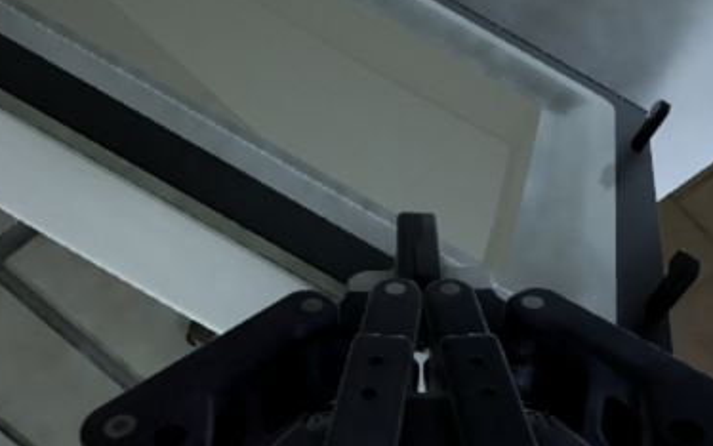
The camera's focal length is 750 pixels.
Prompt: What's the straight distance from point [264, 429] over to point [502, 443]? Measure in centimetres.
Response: It's about 5.9 cm.

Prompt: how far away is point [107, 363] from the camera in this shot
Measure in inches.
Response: Maybe 32.6 in.

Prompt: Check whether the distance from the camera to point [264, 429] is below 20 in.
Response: Yep

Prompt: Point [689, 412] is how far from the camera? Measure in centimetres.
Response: About 13.3 cm.

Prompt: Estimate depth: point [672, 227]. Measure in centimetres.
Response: It's 129.3 cm away.

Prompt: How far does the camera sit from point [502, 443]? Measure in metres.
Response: Somewhere near 0.125 m.

